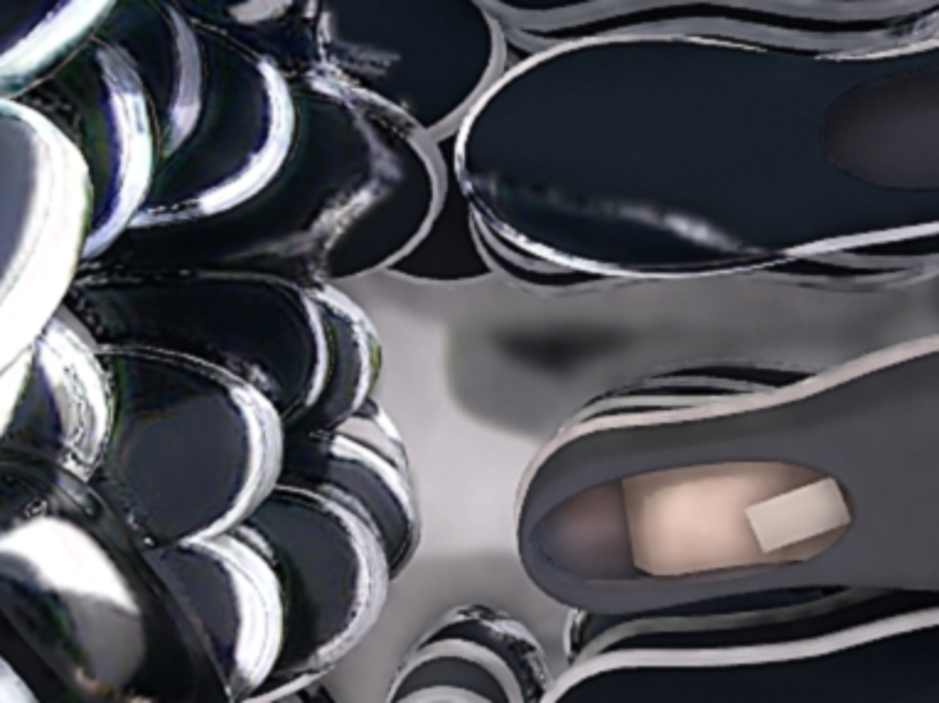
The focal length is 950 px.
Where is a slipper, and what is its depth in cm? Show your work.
Position in the image: (596, 161)
Edge pixels: (792, 54), (799, 257)
Size in the image = √((799 − 792)² + (257 − 54)²) = 203 px
Real size ≈ 7.2 cm
Distance from the camera = focal length × real size ÷ size in the image = 950 × 7.2 ÷ 203 = 33.7 cm
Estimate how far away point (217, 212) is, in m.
0.426
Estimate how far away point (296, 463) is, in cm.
48.7
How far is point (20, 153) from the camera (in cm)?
23.8
